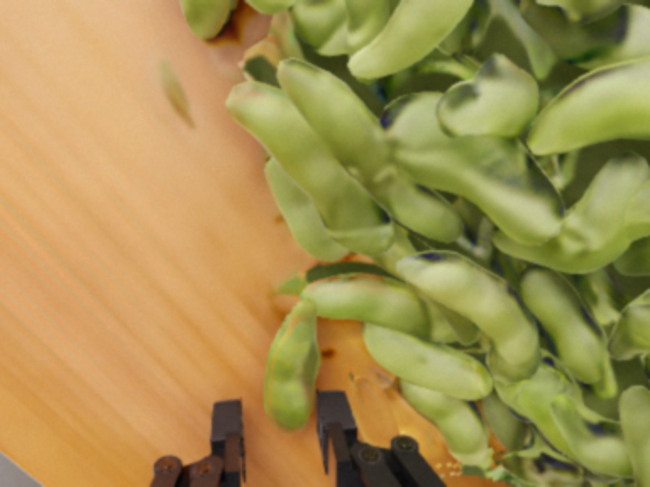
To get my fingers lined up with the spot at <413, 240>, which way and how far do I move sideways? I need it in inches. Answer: Right: 1.5 inches
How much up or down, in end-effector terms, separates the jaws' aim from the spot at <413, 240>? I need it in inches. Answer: Up: 2.2 inches
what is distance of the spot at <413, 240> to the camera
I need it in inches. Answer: 6.2 inches
